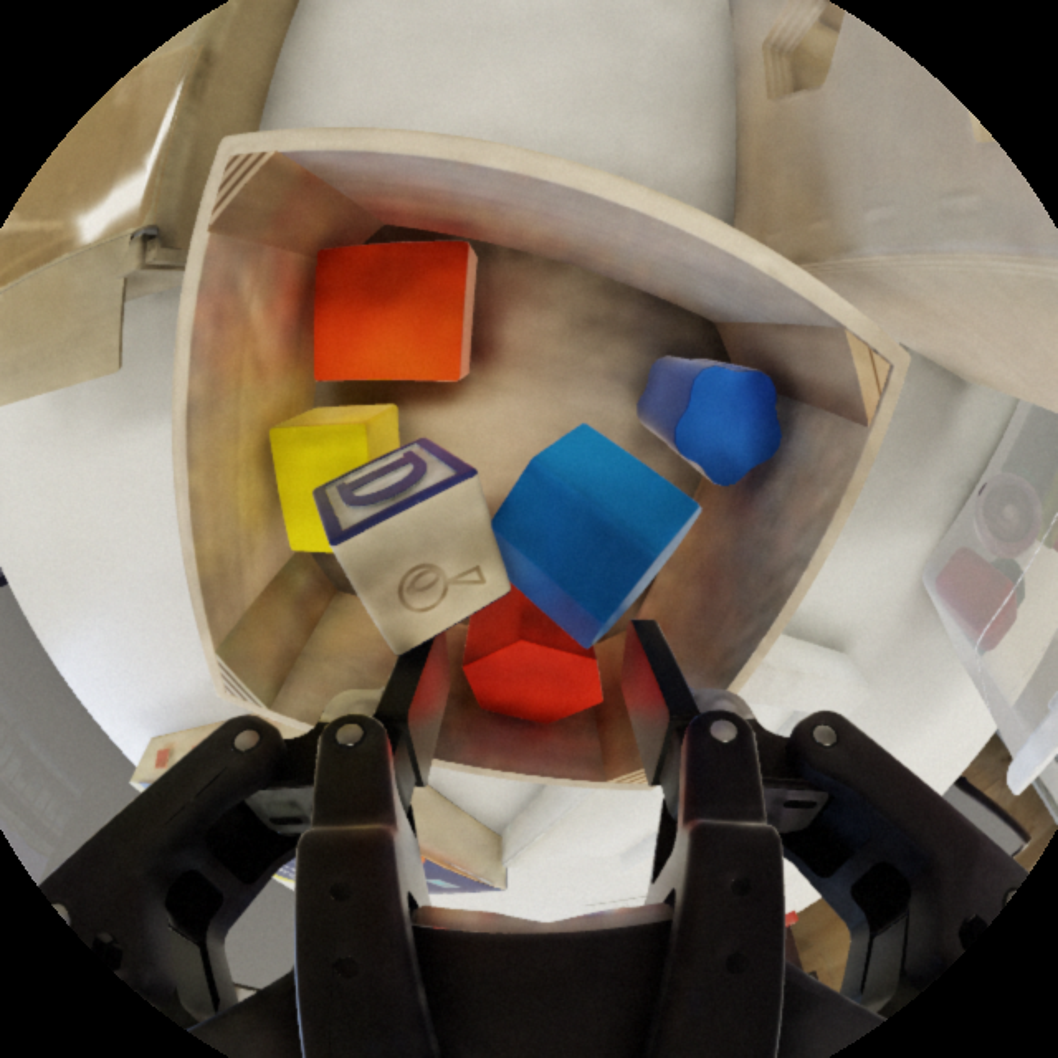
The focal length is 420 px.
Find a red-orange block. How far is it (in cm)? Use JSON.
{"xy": [399, 319], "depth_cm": 8.6}
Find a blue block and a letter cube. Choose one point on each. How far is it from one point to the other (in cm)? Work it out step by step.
Blue block: at (589, 574), depth ~ 7.2 cm
Letter cube: at (428, 579), depth ~ 7.7 cm
Gap across the image ~ 2.9 cm
Depth gap = 7.7 - 7.2 = 0.5 cm
Total distance = sqrt(gap across the image**2 + depth gap**2) = sqrt(2.9**2 + 0.5**2) = 2.9 cm
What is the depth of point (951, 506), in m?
0.133
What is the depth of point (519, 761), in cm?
10.2
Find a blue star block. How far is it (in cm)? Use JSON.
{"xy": [731, 432], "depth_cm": 8.5}
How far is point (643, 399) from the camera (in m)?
0.109
